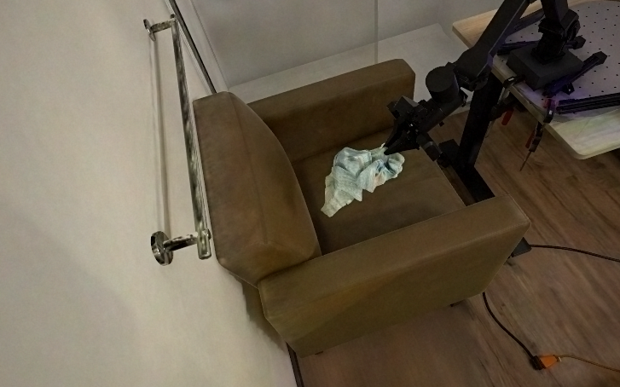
What's the distance to point x=453, y=124 from the camera position?
About 202cm.

Estimate the distance from the camera to the towel located at x=351, y=168.
About 81cm.

What distance separates point x=403, y=239 from the camera?
About 91cm.

What is the distance between the camera and point x=316, y=382?
About 139cm.

